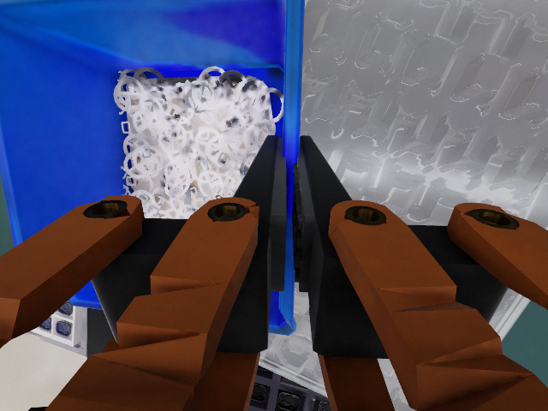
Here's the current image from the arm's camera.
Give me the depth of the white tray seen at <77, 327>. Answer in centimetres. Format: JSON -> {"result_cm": 86.0}
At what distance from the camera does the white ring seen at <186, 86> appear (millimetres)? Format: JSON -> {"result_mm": 135}
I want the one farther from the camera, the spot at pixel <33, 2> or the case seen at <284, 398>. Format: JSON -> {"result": "case seen at <284, 398>"}
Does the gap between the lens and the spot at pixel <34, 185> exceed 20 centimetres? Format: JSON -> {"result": false}
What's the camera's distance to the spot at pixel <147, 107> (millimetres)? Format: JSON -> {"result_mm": 141}
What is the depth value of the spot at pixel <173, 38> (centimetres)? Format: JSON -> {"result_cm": 10.9}
